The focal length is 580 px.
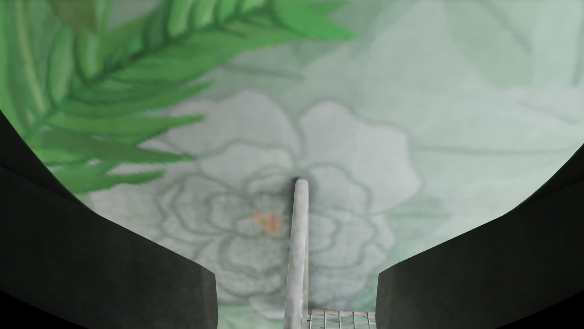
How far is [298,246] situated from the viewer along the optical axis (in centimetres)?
14.6

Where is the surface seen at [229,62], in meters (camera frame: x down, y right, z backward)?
(-0.025, -0.015, -0.144)

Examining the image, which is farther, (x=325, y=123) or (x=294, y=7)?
(x=325, y=123)

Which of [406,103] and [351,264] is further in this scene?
[351,264]

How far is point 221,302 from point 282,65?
10.0 centimetres

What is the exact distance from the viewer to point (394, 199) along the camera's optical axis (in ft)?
0.562

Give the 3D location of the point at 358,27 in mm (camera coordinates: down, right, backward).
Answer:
(-32, 15, -136)

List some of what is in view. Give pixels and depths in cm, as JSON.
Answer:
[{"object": "white goal", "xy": [297, 276], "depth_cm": 13.9}]

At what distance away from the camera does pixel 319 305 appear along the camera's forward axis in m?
0.201

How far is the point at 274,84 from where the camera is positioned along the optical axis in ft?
0.484

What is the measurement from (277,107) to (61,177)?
7.0 centimetres

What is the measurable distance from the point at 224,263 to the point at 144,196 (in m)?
0.036

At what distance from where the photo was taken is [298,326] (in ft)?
0.423

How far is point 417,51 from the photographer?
13.9cm

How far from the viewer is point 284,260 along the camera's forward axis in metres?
0.192

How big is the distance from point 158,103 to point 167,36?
0.068 ft

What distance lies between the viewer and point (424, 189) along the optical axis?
0.551 ft

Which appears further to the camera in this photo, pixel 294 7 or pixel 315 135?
pixel 315 135
